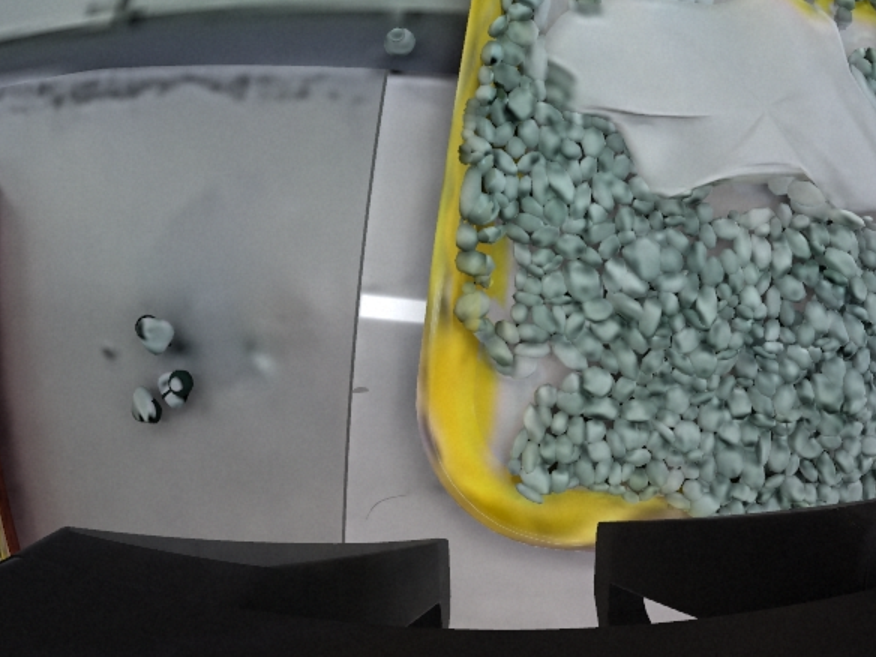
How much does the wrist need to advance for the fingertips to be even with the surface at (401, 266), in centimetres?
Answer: 5.9 centimetres.
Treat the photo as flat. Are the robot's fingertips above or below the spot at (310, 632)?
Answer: Above.
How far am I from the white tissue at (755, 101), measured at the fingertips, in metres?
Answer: 0.127 metres.
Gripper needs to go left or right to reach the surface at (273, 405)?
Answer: Left.
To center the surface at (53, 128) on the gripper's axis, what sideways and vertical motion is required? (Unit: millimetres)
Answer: 156 millimetres left and 105 millimetres up.
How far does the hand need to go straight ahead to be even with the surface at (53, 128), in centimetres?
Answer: 5.6 centimetres.
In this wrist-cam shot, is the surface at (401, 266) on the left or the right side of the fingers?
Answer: Left.
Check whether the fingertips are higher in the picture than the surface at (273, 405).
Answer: No.
